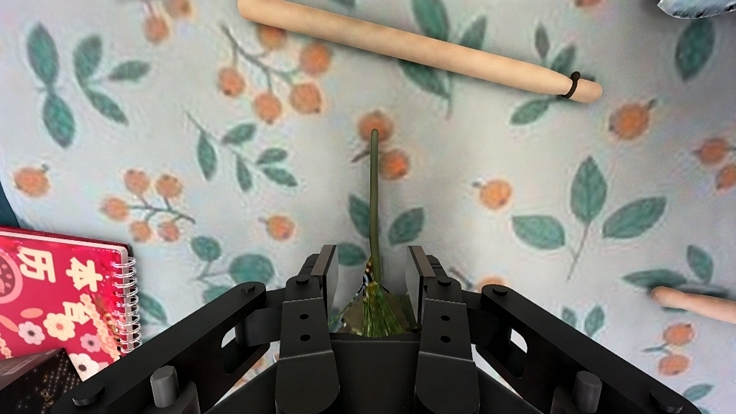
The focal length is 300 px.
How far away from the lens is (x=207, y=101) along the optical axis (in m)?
0.21

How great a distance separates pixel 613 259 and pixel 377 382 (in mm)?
247

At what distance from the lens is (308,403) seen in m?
0.05

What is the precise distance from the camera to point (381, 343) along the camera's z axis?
0.08 meters

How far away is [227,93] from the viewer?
0.21m

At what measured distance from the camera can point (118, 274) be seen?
0.769ft

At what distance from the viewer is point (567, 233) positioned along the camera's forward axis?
0.23 meters

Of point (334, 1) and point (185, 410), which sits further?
point (334, 1)

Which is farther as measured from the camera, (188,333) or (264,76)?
(264,76)

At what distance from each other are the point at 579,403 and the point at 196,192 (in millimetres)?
246

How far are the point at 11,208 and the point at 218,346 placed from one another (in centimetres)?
28.2

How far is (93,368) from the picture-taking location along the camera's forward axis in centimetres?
25.7

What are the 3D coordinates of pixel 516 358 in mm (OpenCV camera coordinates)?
(50, 51, 103)

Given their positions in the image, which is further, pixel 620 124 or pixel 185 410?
pixel 620 124

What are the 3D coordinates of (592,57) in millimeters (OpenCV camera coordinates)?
(147, -98, 199)

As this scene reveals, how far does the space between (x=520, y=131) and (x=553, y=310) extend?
0.15m

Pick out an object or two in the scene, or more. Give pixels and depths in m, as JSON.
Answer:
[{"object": "wooden stick", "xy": [376, 39], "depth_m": 0.186}]

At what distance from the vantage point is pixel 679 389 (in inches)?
10.21
